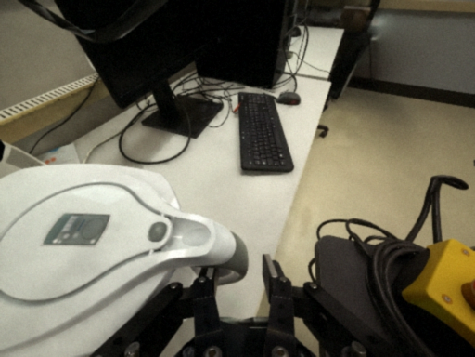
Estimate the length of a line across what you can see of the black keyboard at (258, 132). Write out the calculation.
Real size ≈ 16.0 cm
Opposite edges: (239, 133), (283, 131)
Size in pixels = sqrt((283 - 239)^2 + (133 - 131)^2) = 44 px
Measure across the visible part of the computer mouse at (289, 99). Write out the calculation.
Real size ≈ 9.4 cm
Opposite edges: (277, 99), (300, 99)
Size in pixels = 300 - 277 = 23 px
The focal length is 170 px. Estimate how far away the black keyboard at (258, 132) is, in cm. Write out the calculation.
Distance = focal length * real size / size in pixels = 170 * 16.0 / 44 = 61.8 cm
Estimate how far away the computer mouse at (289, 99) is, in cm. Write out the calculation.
Distance = focal length * real size / size in pixels = 170 * 9.4 / 23 = 69.5 cm
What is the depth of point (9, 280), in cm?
9.7
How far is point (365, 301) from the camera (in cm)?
21.7
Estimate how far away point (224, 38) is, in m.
0.75
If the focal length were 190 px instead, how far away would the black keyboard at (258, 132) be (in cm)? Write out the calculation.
Distance = focal length * real size / size in pixels = 190 * 16.0 / 44 = 69.1 cm
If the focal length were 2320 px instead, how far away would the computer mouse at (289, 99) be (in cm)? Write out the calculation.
Distance = focal length * real size / size in pixels = 2320 * 9.4 / 23 = 948.2 cm
